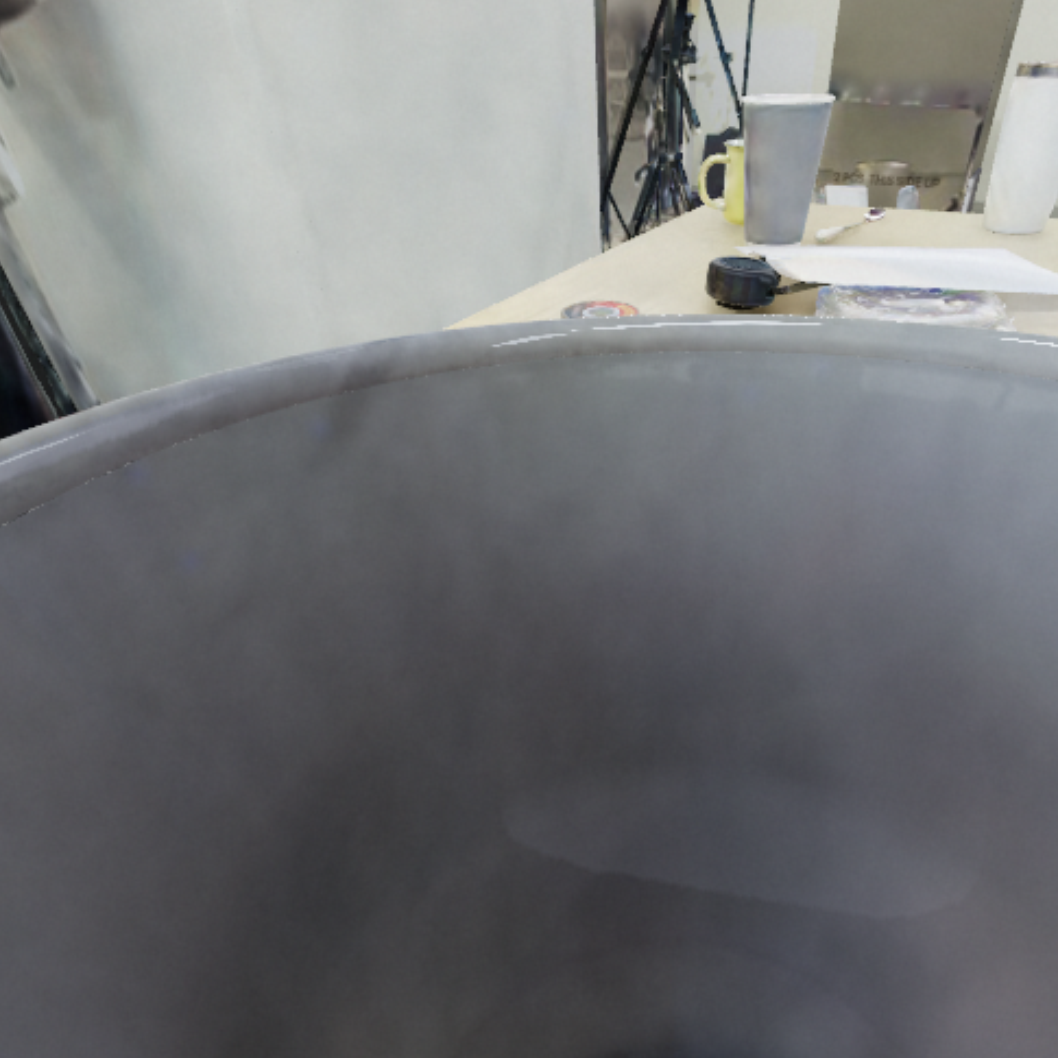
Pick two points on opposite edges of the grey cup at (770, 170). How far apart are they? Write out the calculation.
Actual size: about 7.4 cm
Opposite edges: (744, 170), (818, 170)
Apparent size = 818 - 744 = 74 px
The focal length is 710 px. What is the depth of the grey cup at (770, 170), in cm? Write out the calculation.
Depth = focal length * actual size / apparent size = 710 * 7.4 / 74 = 71.0 cm
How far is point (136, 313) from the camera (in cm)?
151.7
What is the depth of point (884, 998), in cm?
9.3
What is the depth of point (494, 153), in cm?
155.3
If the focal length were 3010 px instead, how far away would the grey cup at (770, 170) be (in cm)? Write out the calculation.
Depth = focal length * actual size / apparent size = 3010 * 7.4 / 74 = 301.0 cm
